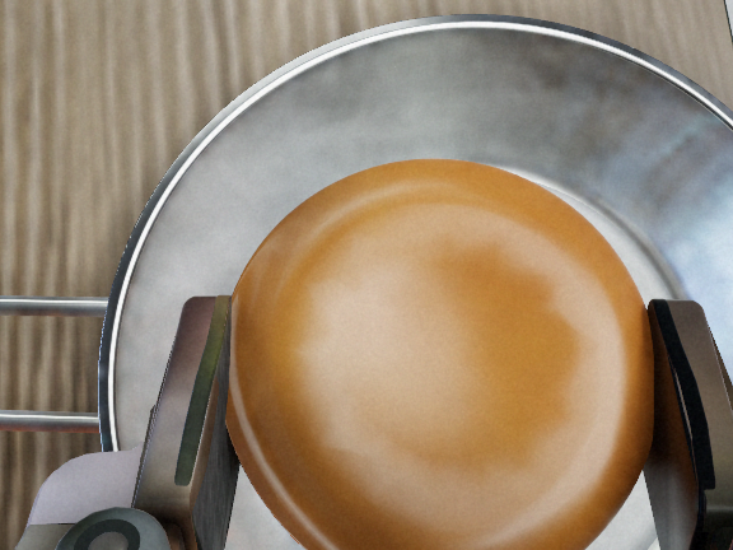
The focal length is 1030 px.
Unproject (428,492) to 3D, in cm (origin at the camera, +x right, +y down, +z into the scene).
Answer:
(0.8, 2.8, 13.4)

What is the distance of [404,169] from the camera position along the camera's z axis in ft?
0.484

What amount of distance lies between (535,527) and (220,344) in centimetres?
4.7

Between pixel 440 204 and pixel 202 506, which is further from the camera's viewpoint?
pixel 440 204

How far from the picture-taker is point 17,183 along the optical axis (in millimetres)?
210

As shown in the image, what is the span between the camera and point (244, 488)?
19.2cm

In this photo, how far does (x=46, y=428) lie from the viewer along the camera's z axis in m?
0.176

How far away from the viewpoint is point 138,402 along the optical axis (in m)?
0.179

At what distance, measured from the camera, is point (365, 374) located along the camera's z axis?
0.459 feet

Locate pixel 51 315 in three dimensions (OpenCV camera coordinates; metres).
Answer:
(-0.054, 0.007, 0.181)

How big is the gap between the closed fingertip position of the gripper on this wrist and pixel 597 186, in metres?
0.073

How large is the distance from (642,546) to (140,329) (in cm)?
10.3

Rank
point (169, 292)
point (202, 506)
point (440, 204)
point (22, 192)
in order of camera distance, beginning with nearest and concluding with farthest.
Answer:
point (202, 506) < point (440, 204) < point (169, 292) < point (22, 192)

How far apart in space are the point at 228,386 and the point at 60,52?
0.108m

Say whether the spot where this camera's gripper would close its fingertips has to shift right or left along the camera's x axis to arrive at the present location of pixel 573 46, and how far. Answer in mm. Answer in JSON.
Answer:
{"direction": "right", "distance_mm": 29}

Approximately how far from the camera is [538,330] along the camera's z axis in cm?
14.0

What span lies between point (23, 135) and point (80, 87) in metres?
0.015

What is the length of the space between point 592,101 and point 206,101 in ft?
0.258

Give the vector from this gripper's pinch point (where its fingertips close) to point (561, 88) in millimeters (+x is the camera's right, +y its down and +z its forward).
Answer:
(28, -44, 49)

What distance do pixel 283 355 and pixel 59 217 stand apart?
0.288 feet

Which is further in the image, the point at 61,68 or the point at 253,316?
the point at 61,68

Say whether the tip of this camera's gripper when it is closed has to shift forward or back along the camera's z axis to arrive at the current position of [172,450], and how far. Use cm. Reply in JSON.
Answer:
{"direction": "back", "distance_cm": 3.1}

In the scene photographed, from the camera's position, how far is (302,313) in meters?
0.141

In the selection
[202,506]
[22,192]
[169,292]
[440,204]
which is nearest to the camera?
[202,506]

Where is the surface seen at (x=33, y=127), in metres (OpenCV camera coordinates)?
(-0.067, -0.030, 0.213)

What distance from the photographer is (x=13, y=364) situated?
20.1 cm
